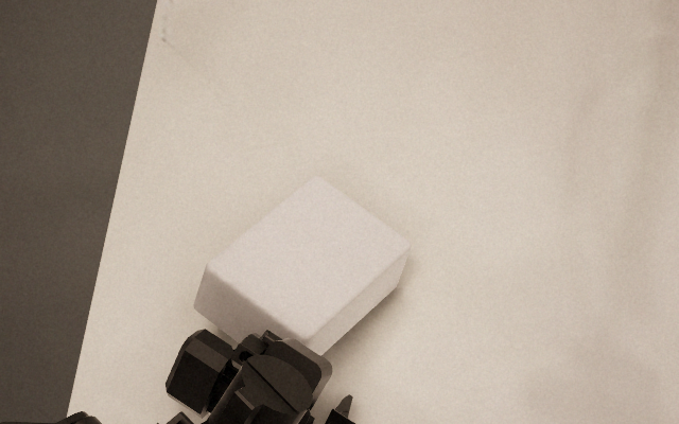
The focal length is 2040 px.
| nearer to lens (the spot at pixel (27,230) / the spot at pixel (361,76)) | the spot at pixel (361,76) |
| the spot at pixel (329,393) to the spot at pixel (371,285) straight line | 0.10m |
| distance from camera to the white bin @ (302,257) | 1.65m |
